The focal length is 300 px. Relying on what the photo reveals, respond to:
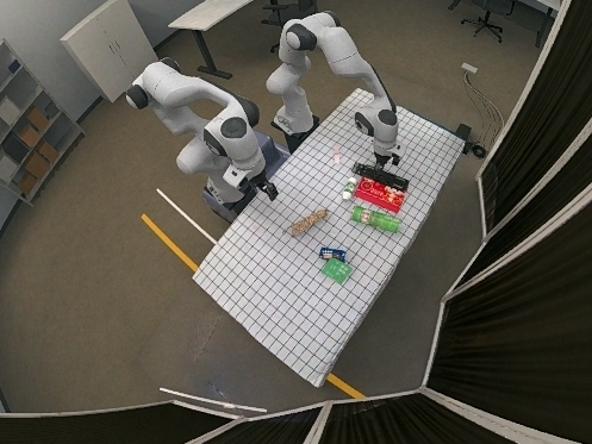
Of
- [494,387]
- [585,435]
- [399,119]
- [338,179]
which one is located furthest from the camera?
[399,119]

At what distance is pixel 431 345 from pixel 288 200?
1.22 metres

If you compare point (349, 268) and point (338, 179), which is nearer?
point (349, 268)

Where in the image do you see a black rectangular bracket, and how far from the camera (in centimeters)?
[397, 183], 125.6 centimeters

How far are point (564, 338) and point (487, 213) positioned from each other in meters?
1.53

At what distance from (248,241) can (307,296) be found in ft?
1.19

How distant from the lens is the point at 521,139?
128.1 centimetres

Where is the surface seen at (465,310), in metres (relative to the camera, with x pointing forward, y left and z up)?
(1.197, -0.790, -0.415)

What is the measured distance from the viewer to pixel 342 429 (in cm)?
90.8

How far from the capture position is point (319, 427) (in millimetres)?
937

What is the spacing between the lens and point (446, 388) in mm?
1099

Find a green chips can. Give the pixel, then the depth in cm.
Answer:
(357, 212), 118.9 cm

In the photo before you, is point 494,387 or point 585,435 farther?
point 494,387

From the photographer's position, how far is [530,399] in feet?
1.55

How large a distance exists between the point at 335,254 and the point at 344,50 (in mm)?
763

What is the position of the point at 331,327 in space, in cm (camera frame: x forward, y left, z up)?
(107.5, -13.2, -40.3)

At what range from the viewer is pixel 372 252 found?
117.2 centimetres

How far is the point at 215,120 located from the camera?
78.0 cm

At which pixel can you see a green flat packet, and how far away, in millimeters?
[336, 271], 1153 millimeters

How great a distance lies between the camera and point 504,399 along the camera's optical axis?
0.59 m
